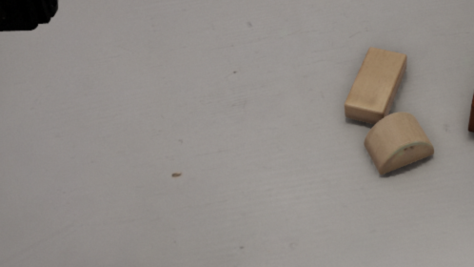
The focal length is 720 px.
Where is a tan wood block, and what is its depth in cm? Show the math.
Location: (370, 76)
Edge pixels: (356, 77), (395, 93)
Span in pixels = √((395 - 356)² + (93 - 77)²) = 42 px
Real span ≈ 3.2 cm
Depth = focal length · real span / span in pixels = 720 · 3.2 / 42 = 54.9 cm
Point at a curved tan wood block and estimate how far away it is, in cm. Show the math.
Location: (394, 142)
Edge pixels: (369, 155), (422, 128)
Span in pixels = √((422 - 369)² + (155 - 128)²) = 59 px
Real span ≈ 4.2 cm
Depth = focal length · real span / span in pixels = 720 · 4.2 / 59 = 51.3 cm
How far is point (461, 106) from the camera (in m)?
0.54
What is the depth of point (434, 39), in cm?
58.5
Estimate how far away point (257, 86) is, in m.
0.58
